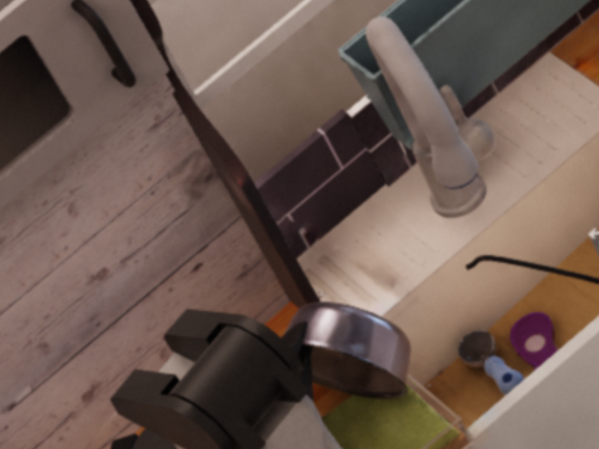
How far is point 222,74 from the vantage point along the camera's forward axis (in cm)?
276.6

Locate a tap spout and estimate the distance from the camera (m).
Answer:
(389, 42), 2.698 m

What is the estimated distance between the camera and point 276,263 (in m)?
2.831

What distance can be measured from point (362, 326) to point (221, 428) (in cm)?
39.3

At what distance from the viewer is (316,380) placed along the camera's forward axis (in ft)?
9.143

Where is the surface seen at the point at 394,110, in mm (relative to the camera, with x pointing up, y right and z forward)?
(98, 81, 2844)

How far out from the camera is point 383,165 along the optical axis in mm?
2928

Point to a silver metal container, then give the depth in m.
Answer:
(368, 353), 2.689 m

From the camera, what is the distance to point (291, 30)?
2.788 m

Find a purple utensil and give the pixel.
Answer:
(529, 344)

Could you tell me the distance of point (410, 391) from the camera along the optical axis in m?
2.779

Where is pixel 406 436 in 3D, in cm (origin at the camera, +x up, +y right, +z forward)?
(-17.6, 8.9, 274.3)

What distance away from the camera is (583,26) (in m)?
2.987

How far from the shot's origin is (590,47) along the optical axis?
296.6cm
